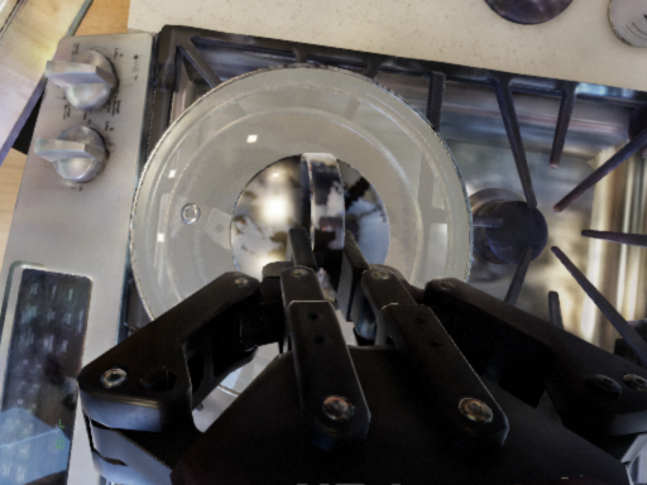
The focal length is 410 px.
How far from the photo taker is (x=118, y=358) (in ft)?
0.27

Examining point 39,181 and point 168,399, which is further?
point 39,181

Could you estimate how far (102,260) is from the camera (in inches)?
13.52

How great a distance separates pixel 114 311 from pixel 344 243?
27.3 cm

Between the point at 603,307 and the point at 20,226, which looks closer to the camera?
the point at 20,226

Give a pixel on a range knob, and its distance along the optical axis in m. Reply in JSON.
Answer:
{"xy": [86, 75], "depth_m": 0.327}

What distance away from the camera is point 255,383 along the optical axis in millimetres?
88

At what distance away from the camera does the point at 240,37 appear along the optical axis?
0.36m

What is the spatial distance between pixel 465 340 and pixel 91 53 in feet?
1.26

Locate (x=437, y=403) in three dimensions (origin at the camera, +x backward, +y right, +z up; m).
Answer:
(-0.082, 0.021, -0.031)

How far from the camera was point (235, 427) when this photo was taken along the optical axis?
0.07 m

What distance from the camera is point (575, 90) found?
42.9 cm

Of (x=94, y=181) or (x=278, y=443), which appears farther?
(x=94, y=181)

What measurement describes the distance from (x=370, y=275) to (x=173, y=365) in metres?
0.07

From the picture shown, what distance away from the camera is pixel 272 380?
0.288ft

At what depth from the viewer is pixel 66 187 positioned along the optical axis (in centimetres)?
35.4

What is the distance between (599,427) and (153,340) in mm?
99

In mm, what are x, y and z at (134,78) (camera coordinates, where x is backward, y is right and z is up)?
(-351, -175, 150)
